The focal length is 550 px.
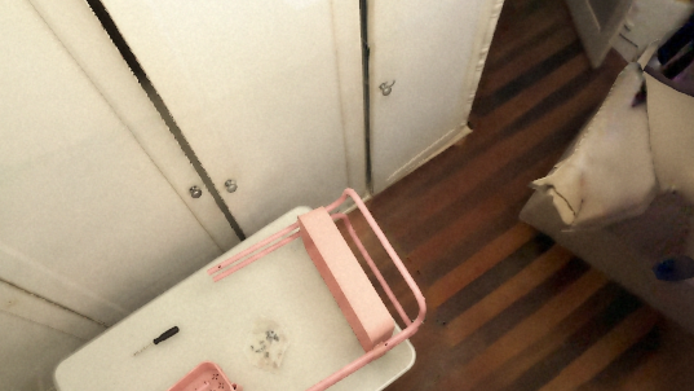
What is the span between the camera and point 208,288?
1721 millimetres

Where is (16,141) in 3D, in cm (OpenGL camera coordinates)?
(-65.1, 10.6, -108.4)

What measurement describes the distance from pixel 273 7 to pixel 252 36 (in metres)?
0.079

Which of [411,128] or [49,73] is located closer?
[49,73]

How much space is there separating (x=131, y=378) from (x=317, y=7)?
1.174 meters

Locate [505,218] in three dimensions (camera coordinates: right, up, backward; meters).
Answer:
(0.716, -0.101, -2.500)

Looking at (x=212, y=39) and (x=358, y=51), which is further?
(x=358, y=51)

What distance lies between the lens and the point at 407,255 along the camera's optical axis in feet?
8.032

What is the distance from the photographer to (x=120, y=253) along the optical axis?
163.5cm

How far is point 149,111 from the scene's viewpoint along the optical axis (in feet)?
4.056

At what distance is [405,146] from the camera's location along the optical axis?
2.237m

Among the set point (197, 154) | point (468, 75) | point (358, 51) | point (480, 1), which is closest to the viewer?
point (197, 154)

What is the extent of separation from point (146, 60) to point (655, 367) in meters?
2.203

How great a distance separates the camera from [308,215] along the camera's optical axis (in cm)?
149.8

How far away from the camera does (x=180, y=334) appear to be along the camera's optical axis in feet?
5.466

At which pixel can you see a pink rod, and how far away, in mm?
(312, 389), 1406 mm

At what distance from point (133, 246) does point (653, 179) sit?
1.829 m

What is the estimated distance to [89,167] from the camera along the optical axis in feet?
4.160

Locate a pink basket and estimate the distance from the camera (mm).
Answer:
[362,306], 1390 mm
